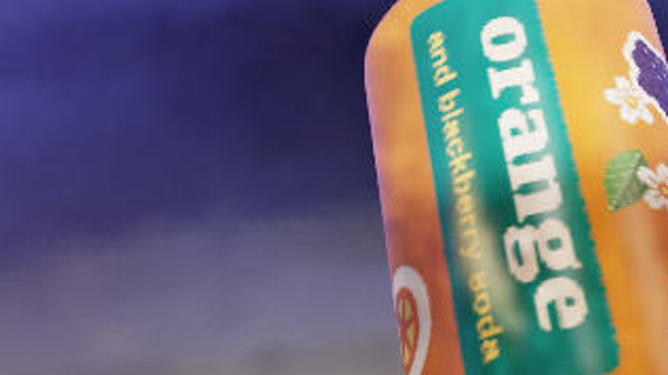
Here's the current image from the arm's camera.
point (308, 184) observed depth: 273 mm.
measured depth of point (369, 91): 212 mm.
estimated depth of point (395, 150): 195 mm.
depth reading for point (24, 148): 249 mm.
